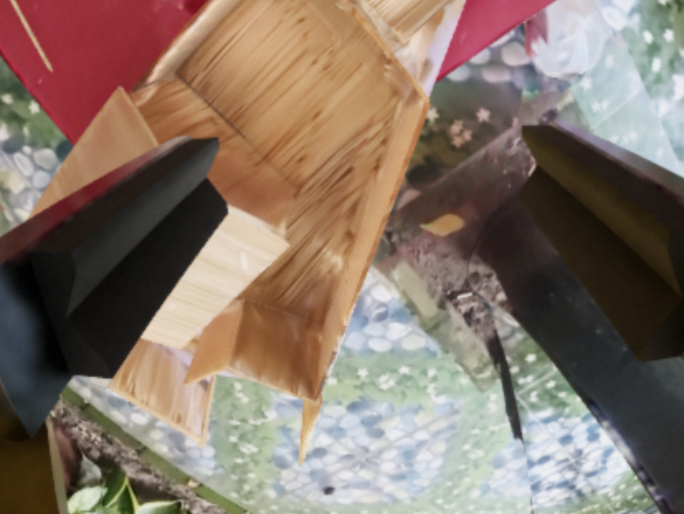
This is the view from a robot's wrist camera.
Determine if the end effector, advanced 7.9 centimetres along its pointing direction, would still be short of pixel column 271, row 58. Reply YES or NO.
YES.

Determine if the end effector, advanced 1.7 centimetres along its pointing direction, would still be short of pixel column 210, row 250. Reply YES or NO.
YES.

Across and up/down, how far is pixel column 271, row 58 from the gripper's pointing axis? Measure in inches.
1.9 inches to the left / 0.8 inches up.

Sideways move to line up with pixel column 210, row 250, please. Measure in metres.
0.062 metres to the left.

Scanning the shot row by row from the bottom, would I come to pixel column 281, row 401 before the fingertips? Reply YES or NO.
YES.

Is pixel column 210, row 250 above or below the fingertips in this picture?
Below.

